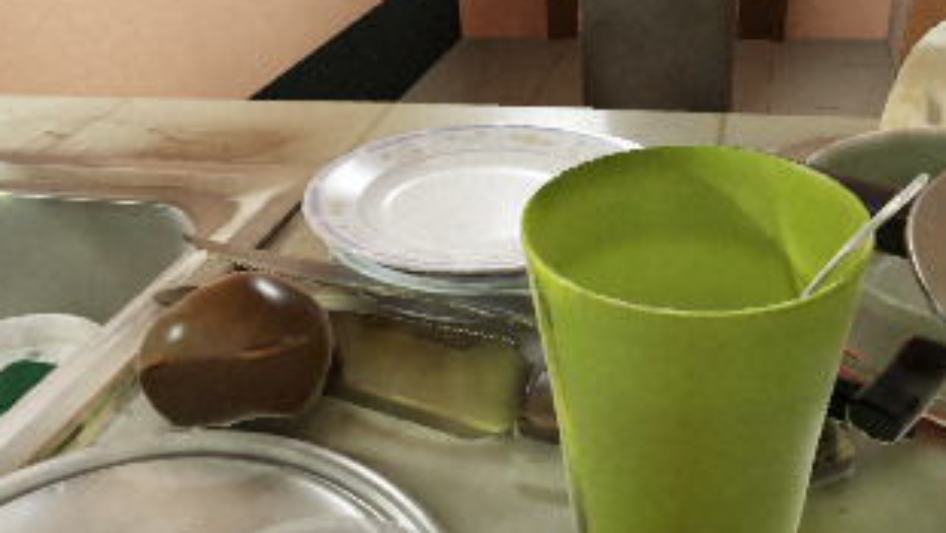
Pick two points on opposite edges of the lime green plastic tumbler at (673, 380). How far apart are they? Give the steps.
Actual span ≈ 7.6 cm
Endpoints: (541, 345), (824, 420)
Span in the image = sqrt((824 - 541)^2 + (420 - 345)^2) = 293 px
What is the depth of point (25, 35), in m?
1.559
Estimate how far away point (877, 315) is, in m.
0.317
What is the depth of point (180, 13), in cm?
196.2
